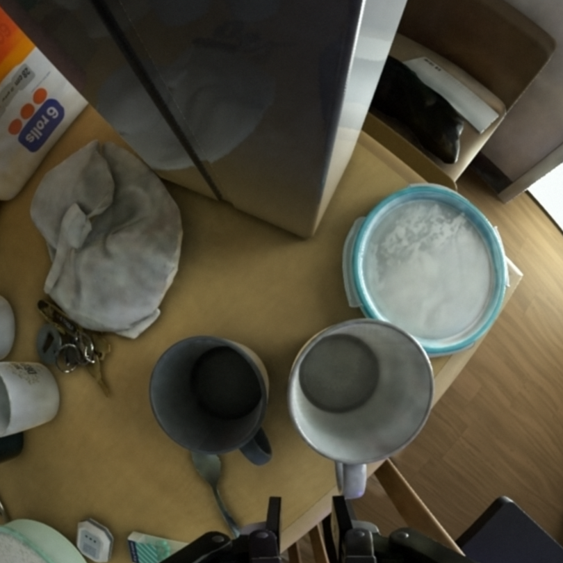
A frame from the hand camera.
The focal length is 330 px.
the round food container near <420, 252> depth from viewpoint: 0.288 metres.
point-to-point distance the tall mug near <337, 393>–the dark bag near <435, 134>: 0.576 metres.
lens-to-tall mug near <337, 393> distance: 0.289 metres.
